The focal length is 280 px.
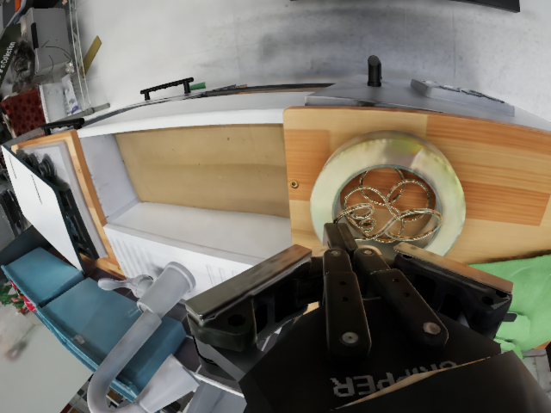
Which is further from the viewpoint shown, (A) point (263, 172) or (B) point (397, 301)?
(A) point (263, 172)

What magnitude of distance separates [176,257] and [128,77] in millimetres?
943

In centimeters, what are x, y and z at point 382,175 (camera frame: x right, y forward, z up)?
(7.9, 19.4, 2.3)

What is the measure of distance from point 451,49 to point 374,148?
63.9 centimetres

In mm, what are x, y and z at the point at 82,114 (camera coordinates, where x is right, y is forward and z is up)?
(-794, 901, 380)

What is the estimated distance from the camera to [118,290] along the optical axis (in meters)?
0.424

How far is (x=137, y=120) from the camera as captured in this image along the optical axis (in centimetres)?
27.2

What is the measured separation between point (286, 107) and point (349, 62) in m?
0.553

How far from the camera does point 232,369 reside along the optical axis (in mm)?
75

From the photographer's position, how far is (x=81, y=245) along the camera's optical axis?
390 mm

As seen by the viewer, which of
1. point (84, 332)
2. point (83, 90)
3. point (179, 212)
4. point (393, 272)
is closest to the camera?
point (393, 272)

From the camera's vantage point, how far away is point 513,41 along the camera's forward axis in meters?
0.432

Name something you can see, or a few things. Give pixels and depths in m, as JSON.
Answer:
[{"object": "gray faucet", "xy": [164, 388], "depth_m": 0.183}, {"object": "tap lever", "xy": [133, 285], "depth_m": 0.319}, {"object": "curled gold wire", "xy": [345, 199], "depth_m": 0.205}, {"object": "cabinet door", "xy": [424, 94], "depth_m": 0.247}, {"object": "curly gold wire", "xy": [393, 236], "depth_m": 0.168}, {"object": "white panel", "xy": [31, 189], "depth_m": 0.376}]

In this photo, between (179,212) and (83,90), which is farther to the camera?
(83,90)

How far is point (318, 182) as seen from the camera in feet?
0.620

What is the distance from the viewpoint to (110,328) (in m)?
0.305

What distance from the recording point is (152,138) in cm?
37.1

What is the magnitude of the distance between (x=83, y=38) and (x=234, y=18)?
83.7cm
